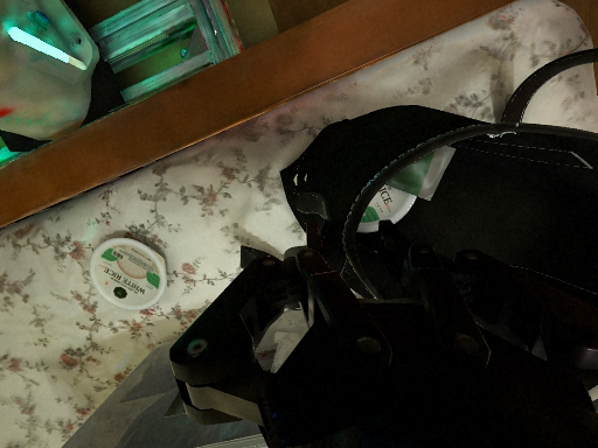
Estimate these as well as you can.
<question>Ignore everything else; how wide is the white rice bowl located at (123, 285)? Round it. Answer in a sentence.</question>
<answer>The estimated width of the white rice bowl located at (123, 285) is 13 cm.</answer>
